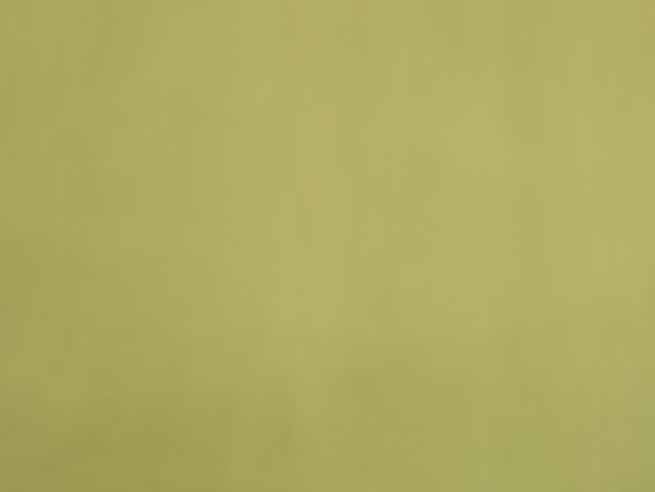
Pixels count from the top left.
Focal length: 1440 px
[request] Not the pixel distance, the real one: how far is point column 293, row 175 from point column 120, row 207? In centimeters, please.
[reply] 0.4 cm
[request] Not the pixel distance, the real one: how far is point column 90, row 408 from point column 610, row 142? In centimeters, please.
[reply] 1.6 cm
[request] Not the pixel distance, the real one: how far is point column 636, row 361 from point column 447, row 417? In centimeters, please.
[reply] 0.5 cm
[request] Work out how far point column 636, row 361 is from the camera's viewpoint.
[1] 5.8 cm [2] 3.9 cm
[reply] [2]
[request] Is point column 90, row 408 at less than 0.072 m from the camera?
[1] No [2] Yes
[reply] [2]
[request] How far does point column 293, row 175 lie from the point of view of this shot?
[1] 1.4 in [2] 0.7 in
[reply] [1]
